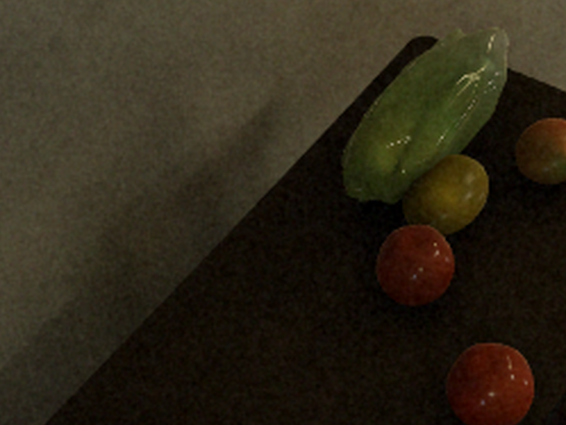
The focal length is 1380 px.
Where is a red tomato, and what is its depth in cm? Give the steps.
Position in the image: (423, 255)
Edges: (415, 225), (415, 306)
Size in the image = 306 - 225 = 81 px
Physical size ~ 5.7 cm
Depth = focal length * physical size / size in the image = 1380 * 5.7 / 81 = 97.1 cm
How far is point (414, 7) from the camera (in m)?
1.371
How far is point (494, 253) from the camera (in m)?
1.023
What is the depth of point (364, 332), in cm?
99.6
